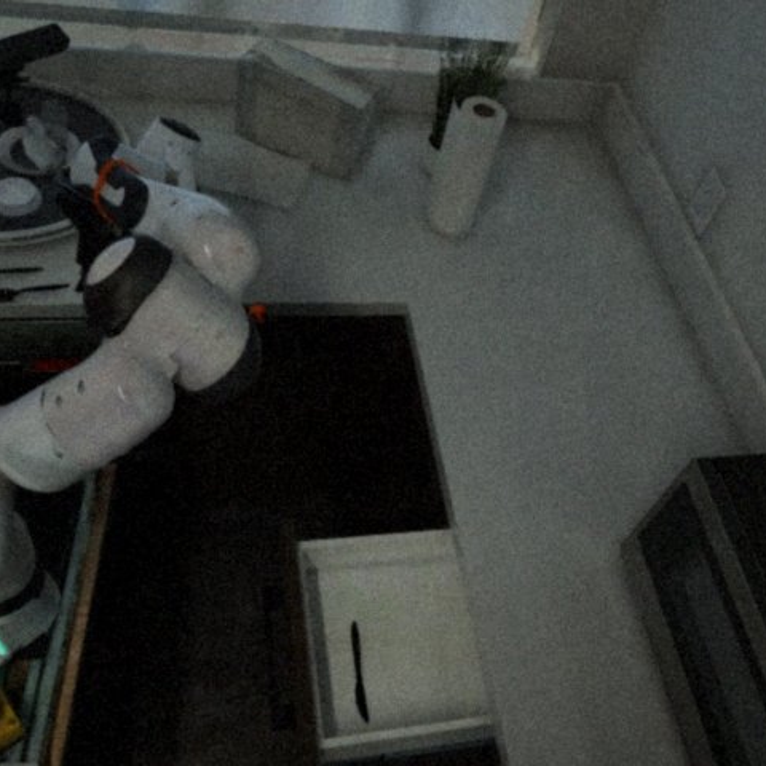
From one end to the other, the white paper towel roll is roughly 0.29 meters.
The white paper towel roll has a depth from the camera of 1.62 meters.
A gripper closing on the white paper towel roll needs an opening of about 0.11 meters.
